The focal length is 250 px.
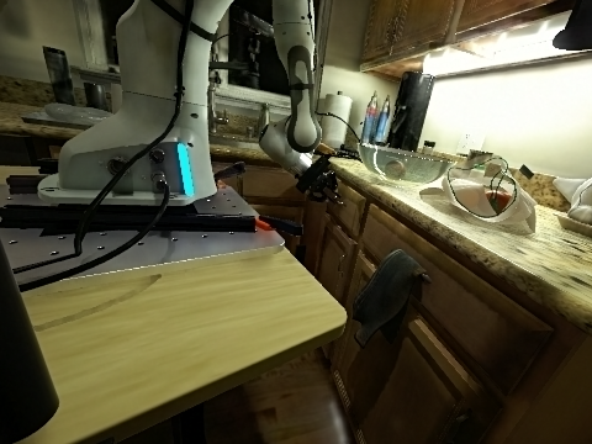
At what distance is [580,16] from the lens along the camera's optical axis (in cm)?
16.4

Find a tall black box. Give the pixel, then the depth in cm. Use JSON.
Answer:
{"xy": [419, 89], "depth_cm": 107.1}

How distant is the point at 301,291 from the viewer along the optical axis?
30.3cm

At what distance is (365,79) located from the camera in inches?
59.80

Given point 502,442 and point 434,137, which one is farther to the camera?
point 434,137

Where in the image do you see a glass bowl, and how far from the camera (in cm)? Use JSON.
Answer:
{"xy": [408, 162], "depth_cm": 59.7}

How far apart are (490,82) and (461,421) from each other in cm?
123.7

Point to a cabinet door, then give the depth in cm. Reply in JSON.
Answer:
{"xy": [329, 253], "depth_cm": 106.5}

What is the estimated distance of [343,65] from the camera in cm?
146.6

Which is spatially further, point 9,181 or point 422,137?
point 422,137

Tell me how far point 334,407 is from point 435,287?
32.28 inches

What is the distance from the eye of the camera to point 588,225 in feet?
1.535

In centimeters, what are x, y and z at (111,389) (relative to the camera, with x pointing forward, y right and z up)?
(18.8, -12.5, -11.7)

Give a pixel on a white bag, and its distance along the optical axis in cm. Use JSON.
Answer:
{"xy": [489, 169], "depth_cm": 53.7}

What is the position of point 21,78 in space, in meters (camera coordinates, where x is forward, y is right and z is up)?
(1.259, -1.205, 0.644)

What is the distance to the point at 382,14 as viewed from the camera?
122.3 cm

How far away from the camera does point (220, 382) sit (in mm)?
201

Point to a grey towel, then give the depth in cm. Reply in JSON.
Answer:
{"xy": [392, 285], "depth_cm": 51.6}

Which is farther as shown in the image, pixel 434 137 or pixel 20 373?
pixel 434 137

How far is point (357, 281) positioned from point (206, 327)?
2.108 ft

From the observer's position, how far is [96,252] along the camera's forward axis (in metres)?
0.316

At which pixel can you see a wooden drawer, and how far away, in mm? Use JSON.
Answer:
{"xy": [344, 210], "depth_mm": 897}

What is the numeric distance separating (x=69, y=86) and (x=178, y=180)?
1211 millimetres
